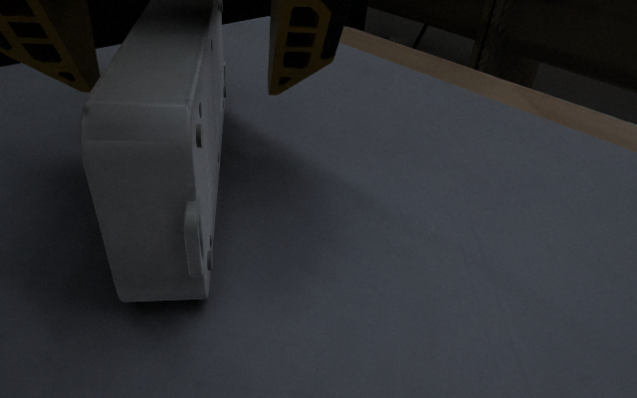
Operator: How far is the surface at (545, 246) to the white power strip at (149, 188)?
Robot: 16.0 centimetres
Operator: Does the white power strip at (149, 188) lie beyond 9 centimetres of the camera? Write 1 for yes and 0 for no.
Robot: 1
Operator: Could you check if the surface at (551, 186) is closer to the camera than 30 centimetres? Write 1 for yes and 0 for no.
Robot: 1
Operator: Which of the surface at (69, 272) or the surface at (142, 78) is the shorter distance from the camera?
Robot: the surface at (142, 78)
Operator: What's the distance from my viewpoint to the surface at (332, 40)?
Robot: 18.4 centimetres
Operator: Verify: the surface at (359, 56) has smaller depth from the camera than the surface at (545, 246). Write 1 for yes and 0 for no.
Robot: 0
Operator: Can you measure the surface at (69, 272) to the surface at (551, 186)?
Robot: 22.0 centimetres
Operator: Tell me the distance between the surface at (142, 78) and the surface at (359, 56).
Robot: 26.7 centimetres
